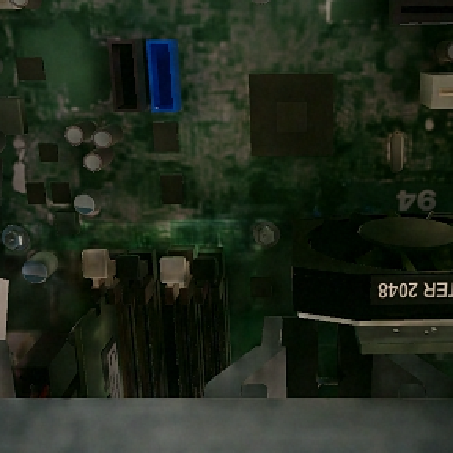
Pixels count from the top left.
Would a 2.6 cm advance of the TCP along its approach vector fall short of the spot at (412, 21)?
No

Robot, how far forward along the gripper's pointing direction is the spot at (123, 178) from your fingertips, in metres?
0.016 m

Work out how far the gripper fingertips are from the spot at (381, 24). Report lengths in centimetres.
8.6 cm

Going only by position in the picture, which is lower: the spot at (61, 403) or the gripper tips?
The spot at (61, 403)

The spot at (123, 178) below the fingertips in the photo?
No

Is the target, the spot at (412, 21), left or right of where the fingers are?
Right

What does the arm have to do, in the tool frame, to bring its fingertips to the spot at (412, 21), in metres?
Right by 0.021 m, up by 0.083 m, forward by 0.012 m

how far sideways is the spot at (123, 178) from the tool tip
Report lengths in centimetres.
Left by 5.7 cm

